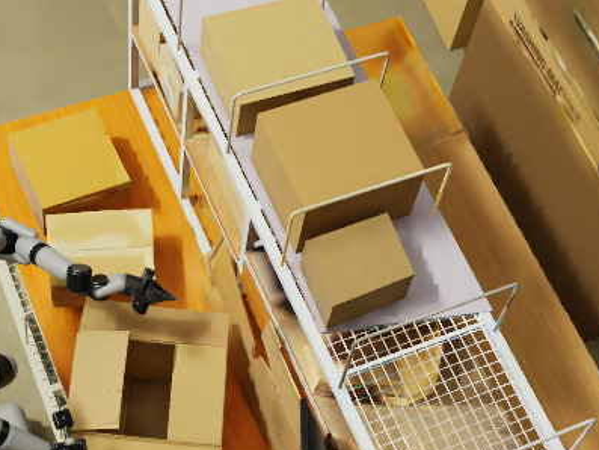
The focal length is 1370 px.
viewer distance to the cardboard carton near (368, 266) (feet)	11
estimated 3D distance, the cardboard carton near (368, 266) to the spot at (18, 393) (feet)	6
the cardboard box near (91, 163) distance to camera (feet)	13
